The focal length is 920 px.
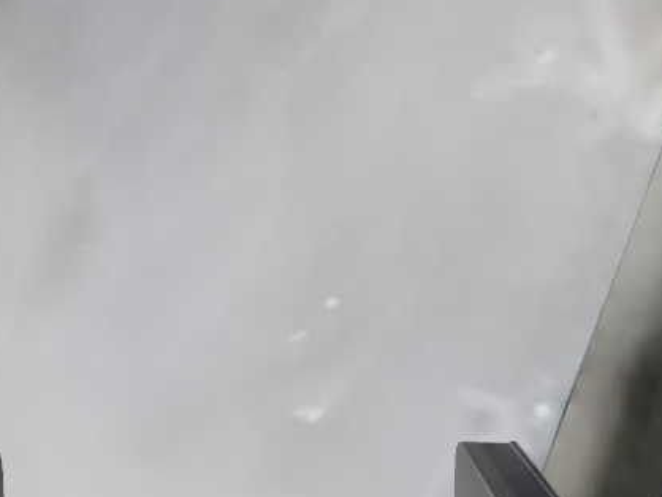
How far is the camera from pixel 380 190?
39.8cm

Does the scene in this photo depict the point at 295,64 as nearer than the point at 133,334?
Yes

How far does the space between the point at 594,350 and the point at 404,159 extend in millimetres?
344

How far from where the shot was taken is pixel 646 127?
39.4 centimetres

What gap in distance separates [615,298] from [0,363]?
43.1 cm

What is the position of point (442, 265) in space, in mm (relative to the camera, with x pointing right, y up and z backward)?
(49, -7, -411)

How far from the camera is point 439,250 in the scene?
40.9cm

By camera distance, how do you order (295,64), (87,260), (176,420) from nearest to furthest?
(295,64)
(87,260)
(176,420)

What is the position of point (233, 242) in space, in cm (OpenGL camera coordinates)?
(-4.3, 0.2, -40.4)

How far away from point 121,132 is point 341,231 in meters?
0.105

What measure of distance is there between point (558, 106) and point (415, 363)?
0.130 m

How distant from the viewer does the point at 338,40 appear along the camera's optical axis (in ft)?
1.232

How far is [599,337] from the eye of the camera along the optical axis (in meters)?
0.675

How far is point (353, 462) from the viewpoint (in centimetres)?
44.5

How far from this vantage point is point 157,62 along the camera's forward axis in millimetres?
375

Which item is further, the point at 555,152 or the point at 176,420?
the point at 176,420

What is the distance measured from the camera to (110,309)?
413 millimetres

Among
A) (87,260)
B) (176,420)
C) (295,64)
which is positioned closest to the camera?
(295,64)

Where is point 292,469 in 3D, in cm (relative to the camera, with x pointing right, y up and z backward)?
(-1.9, -10.7, -44.5)

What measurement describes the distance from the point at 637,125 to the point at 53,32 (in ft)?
0.804

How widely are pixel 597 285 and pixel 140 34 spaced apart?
227mm

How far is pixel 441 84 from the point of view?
0.384m
